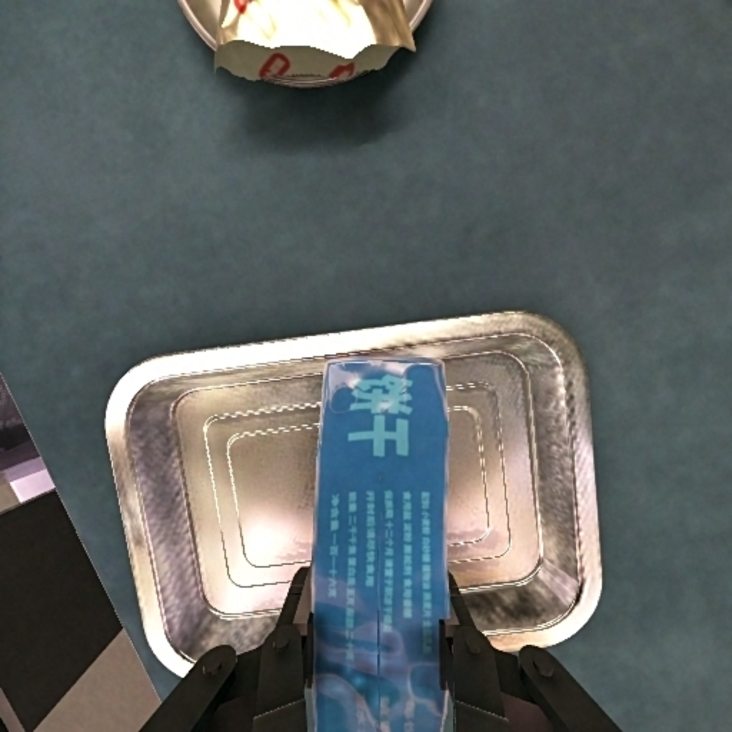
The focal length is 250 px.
Which of these is closer to the viewer: the point at column 443, row 136 or the blue biscuit box at column 360, row 549?
Answer: blue biscuit box at column 360, row 549
Which of these is closer to the viewer: the point at column 137, row 312 or the point at column 283, row 641?
Answer: point at column 283, row 641
Q: distance between the blue biscuit box at column 360, row 549 and the point at column 443, row 136? Measure in cm. Number only.
Answer: 20.4
How far away from the viewer does the point at column 506, row 77 sit? Measure in cm. Number only.
Answer: 13.9
I want to know how far the point at column 270, row 412 is from the camera. Measure in cm. Number only.
Answer: 14.8
